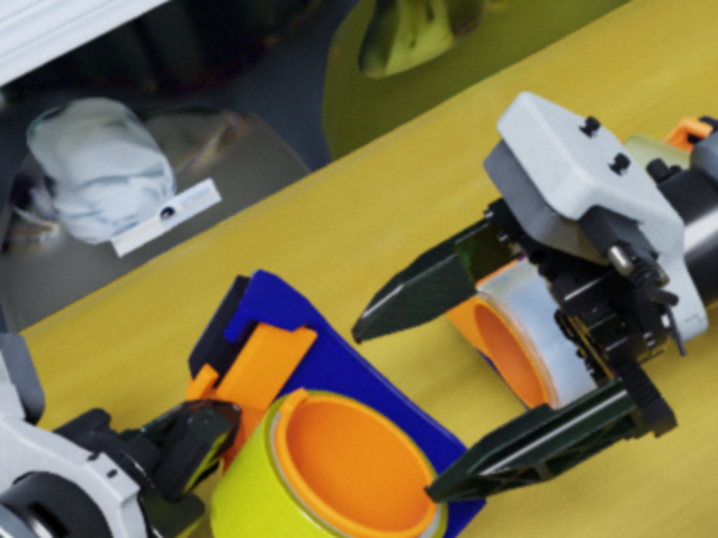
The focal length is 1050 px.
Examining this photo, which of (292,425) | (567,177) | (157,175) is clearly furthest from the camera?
(157,175)

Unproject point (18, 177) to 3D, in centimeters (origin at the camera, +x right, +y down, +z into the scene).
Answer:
(-30.5, -8.2, 94.1)

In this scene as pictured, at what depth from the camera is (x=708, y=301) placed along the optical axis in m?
0.37

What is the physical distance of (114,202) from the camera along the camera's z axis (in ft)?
2.57

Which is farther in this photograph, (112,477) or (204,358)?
(204,358)

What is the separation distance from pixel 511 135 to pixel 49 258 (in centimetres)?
65.0

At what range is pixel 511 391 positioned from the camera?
60.3cm

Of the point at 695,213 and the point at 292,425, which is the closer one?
the point at 695,213

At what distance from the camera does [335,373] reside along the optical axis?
18.52 inches

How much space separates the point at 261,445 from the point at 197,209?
1.435 feet

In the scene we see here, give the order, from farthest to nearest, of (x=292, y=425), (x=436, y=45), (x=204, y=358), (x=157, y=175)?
(x=436, y=45)
(x=157, y=175)
(x=204, y=358)
(x=292, y=425)

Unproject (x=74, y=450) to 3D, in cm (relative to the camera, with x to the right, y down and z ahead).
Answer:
(-10.2, 6.5, 37.2)

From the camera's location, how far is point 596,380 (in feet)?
1.30

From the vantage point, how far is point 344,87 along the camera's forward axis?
1026mm

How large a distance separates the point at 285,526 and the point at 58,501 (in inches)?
3.23

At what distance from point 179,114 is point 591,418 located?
672 millimetres

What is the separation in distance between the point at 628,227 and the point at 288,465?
0.503ft

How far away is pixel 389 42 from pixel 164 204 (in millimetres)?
250

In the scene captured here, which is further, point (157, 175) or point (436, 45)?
point (436, 45)

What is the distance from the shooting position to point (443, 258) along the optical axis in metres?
0.41

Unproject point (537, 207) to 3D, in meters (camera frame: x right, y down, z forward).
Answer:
(0.055, -0.019, 0.324)

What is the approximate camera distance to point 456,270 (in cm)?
41.3

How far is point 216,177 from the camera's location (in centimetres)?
92.7
